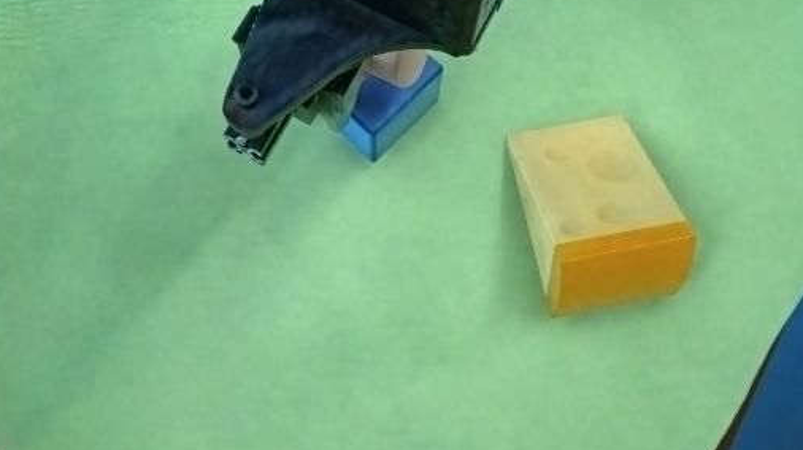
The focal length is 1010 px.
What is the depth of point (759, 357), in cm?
28.2
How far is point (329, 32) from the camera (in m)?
0.211
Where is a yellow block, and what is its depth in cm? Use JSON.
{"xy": [591, 246], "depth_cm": 26.4}
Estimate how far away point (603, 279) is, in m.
0.268
